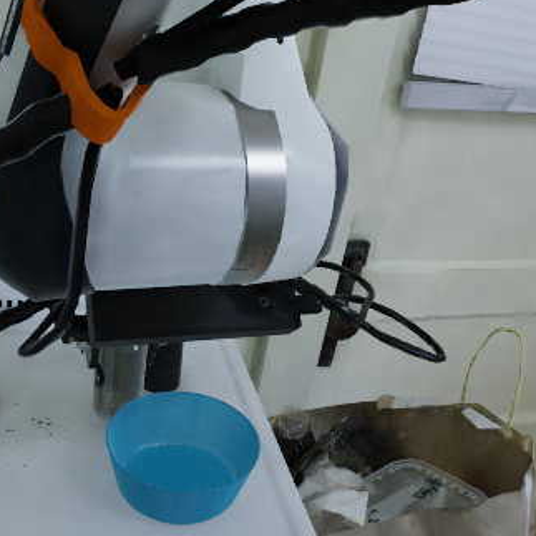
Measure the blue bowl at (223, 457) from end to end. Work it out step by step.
Physical size ≈ 11.7 cm
Endpoints: (109, 458), (258, 458)
Size in the image = 258 - 109 = 149 px
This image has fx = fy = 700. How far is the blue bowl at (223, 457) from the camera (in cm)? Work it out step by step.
Depth = focal length × physical size / size in the image = 700 × 11.7 / 149 = 55.0 cm
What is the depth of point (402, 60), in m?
0.962
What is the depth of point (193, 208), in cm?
29.5
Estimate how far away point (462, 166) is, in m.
1.094
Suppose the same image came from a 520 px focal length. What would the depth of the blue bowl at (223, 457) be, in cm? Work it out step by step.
Depth = focal length × physical size / size in the image = 520 × 11.7 / 149 = 40.8 cm
